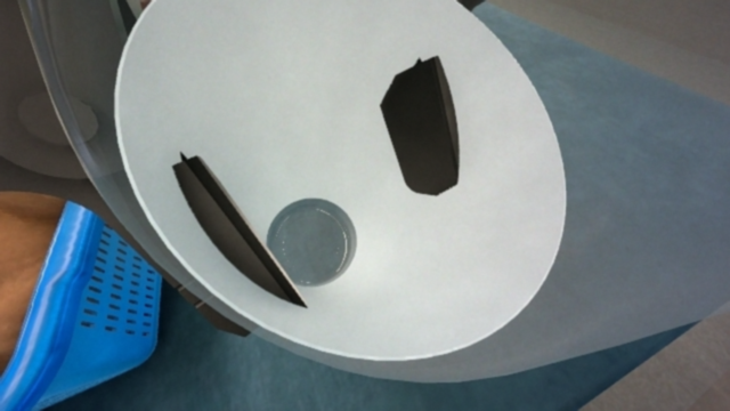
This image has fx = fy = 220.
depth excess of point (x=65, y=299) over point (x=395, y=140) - 4.0 centimeters
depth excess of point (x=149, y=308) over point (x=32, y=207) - 5.7 centimeters
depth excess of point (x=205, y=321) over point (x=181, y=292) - 16.5 centimeters
